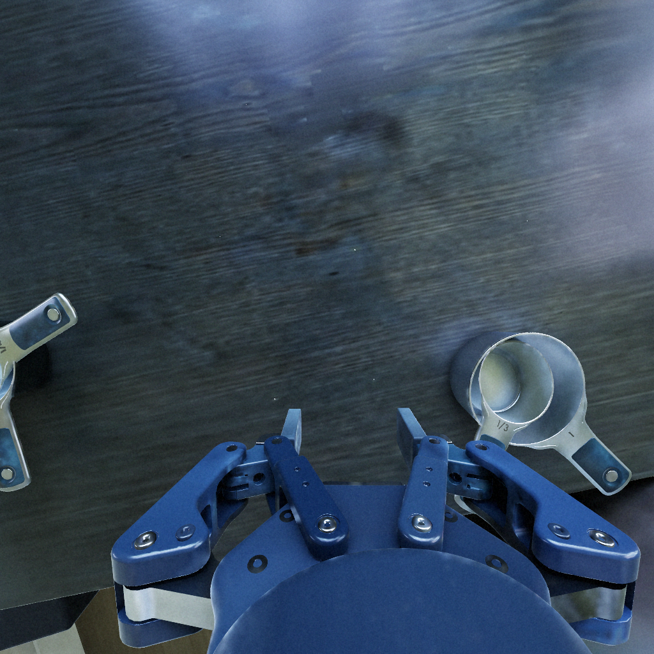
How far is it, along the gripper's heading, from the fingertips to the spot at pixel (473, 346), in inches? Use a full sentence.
The forward offset of the spot at pixel (473, 346) from the gripper's fingertips along the gripper's pointing direction is 2.5 inches.
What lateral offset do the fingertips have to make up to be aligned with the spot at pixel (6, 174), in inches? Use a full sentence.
Compared with the fingertips, the spot at pixel (6, 174) sits off to the side by 11.1 inches left.
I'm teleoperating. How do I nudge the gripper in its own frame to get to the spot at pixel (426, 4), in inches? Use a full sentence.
Along the gripper's own axes, the spot at pixel (426, 4) is offset from the fingertips by 2.6 inches right, 12.2 inches up and 3.6 inches forward.
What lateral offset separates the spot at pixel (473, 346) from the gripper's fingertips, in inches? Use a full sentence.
To be in line with the spot at pixel (473, 346), the fingertips should slide 4.2 inches right.
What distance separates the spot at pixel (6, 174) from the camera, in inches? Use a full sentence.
The range from the camera to the spot at pixel (6, 174) is 9.7 inches.
